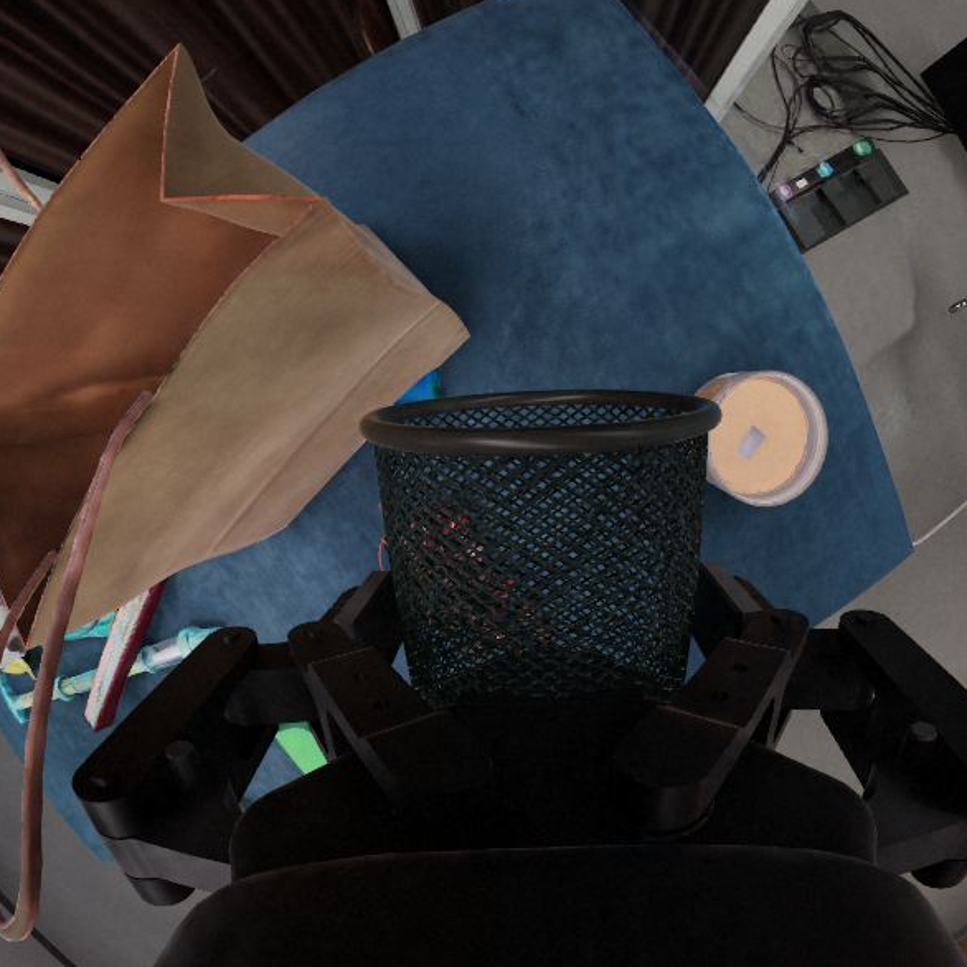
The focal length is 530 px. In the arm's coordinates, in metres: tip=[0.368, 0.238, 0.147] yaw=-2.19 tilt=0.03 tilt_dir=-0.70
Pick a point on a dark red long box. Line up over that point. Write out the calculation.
Dark red long box: at (132, 629)
Going straight down, the gripper lands at: (541, 472)
Offset right in the picture ≈ -0.364 m
Offset up in the picture ≈ -0.134 m
Picture right, in the arm's axes = (cos(yaw), sin(yaw)) = (cos(-2.19), sin(-2.19)) = (-0.580, -0.814)
Picture up, in the arm's axes = (-sin(yaw), cos(yaw)) = (0.814, -0.580)
Move = offset right × picture right + offset up × picture up = -0.364 × (-0.580, -0.814) + (-0.134) × (0.814, -0.580) = (0.102, 0.374) m
Target = tip + move = (0.368, 0.238) + (0.102, 0.374) = (0.470, 0.612) m
Distance to move = √(0.102² + 0.374²) = 0.388 m
Lined up to begin with (within 0.02 m)? 0.388 ≥ 0.02, so no
